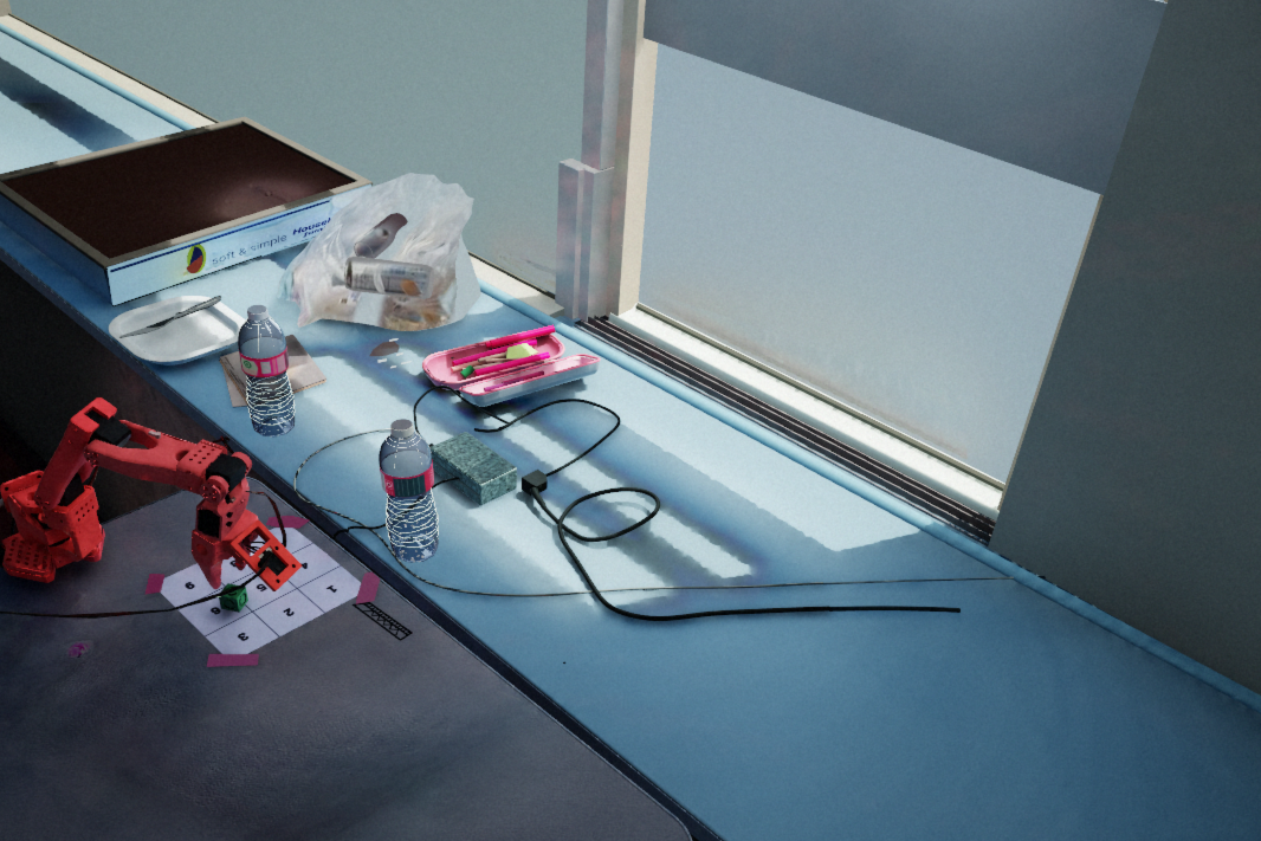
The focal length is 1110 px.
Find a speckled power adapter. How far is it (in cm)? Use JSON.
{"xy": [484, 474], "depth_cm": 155.4}
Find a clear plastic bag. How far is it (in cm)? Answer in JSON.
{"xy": [311, 269], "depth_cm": 196.1}
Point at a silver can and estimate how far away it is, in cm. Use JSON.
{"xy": [392, 276], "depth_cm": 188.7}
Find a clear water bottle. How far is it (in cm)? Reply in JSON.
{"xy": [402, 515], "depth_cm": 140.3}
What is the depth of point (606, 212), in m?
1.92
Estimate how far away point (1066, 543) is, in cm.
148.3
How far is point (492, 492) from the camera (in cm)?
156.2
